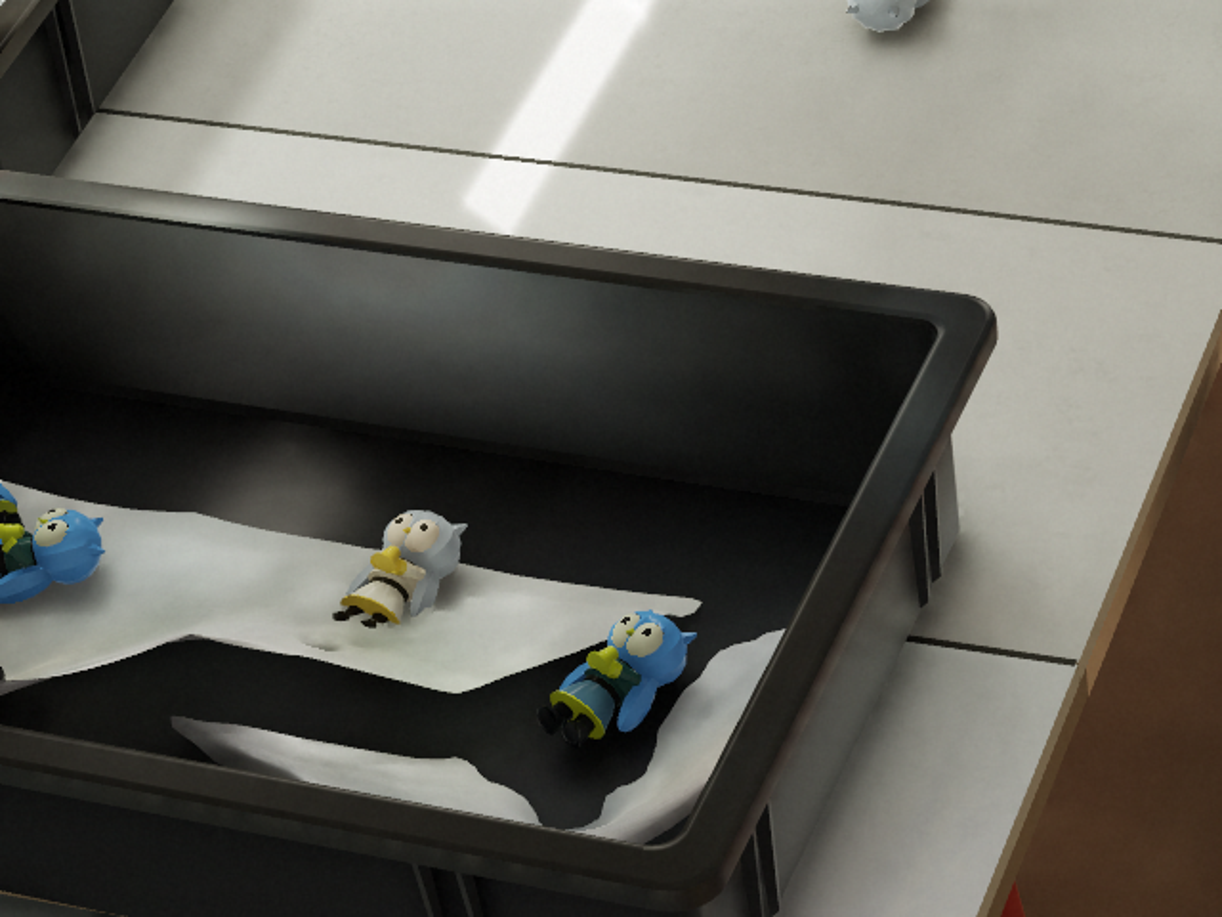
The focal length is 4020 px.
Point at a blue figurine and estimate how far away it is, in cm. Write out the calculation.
Pixel: (31, 560)
Edges: (39, 517), (57, 582)
Size in the image = √((57 - 39)² + (582 - 517)²) = 67 px
Actual size ≈ 2.5 cm
Depth = focal length · actual size / size in the image = 4020 · 2.5 / 67 = 150.0 cm
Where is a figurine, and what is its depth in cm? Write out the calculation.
Pixel: (424, 558)
Edges: (372, 555), (437, 594)
Size in the image = √((437 - 372)² + (594 - 555)²) = 76 px
Actual size ≈ 2.8 cm
Depth = focal length · actual size / size in the image = 4020 · 2.8 / 76 = 148.1 cm
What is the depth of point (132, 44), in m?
1.775
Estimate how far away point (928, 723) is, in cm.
138.4
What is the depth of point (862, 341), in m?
1.430
